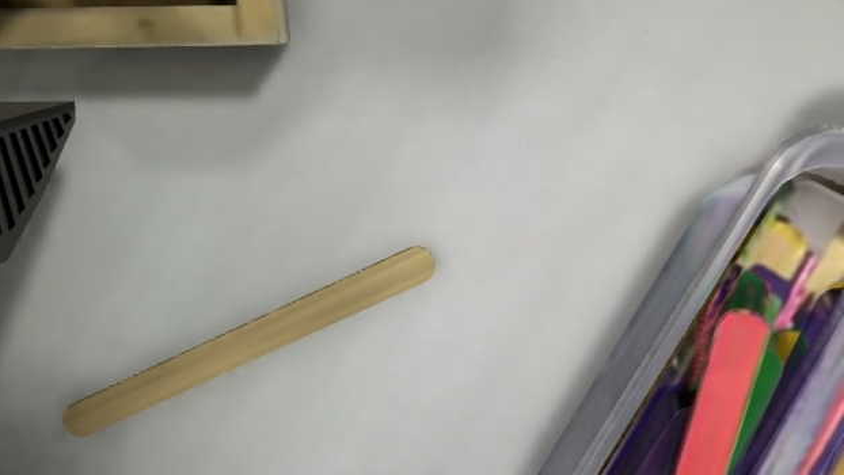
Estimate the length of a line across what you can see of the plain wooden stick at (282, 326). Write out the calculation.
Real size ≈ 11.0 cm
Endpoints: (65, 427), (432, 257)
Size in the image = sqrt((432 - 65)^2 + (427 - 257)^2) = 404 px
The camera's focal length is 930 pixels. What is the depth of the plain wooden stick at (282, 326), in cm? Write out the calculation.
Depth = focal length * real size / size in the image = 930 * 11.0 / 404 = 25.3 cm
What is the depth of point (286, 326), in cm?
24.4
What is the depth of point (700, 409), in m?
0.186
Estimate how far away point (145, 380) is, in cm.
24.9
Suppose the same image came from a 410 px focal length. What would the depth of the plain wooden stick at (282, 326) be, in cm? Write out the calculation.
Depth = focal length * real size / size in the image = 410 * 11.0 / 404 = 11.2 cm
